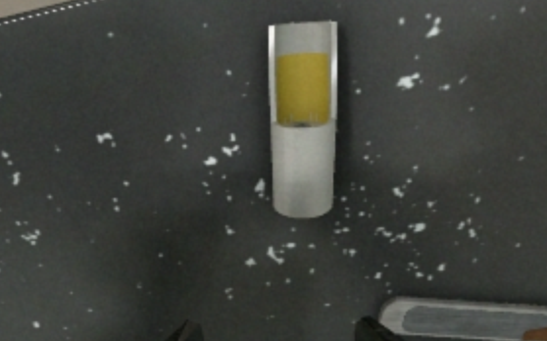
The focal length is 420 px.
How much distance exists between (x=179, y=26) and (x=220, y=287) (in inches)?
4.07

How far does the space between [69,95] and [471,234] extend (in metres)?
0.162

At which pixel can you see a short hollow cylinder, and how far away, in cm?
(291, 59), 14.3 cm

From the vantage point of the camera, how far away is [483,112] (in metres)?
0.156

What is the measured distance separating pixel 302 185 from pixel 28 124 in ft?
0.328

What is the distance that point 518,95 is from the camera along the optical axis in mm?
154

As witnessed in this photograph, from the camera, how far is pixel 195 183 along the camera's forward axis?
16.0 cm

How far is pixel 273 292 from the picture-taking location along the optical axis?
0.181 metres

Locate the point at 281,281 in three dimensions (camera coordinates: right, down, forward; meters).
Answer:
(0.003, 0.051, 0.178)

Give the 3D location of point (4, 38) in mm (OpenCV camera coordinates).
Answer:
(-87, -40, 140)

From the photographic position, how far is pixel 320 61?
14.2 cm

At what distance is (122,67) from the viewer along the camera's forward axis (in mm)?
145

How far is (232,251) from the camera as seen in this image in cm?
17.2

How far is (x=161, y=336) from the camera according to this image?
18.8 cm
